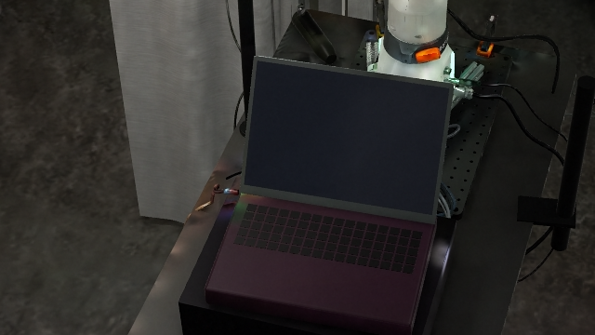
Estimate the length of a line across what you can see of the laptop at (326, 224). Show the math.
True span ≈ 42.5 cm
Opposite edges: (309, 321), (354, 68)
Span in pixels = √((354 - 309)² + (321 - 68)²) = 257 px
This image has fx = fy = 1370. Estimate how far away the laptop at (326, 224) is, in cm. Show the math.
Depth = focal length × true span / span in pixels = 1370 × 42.5 / 257 = 226.6 cm
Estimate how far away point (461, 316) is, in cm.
232.1
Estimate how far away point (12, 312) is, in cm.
357.5
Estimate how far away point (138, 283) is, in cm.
363.1
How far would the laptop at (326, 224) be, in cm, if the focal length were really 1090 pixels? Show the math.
Depth = focal length × true span / span in pixels = 1090 × 42.5 / 257 = 180.3 cm
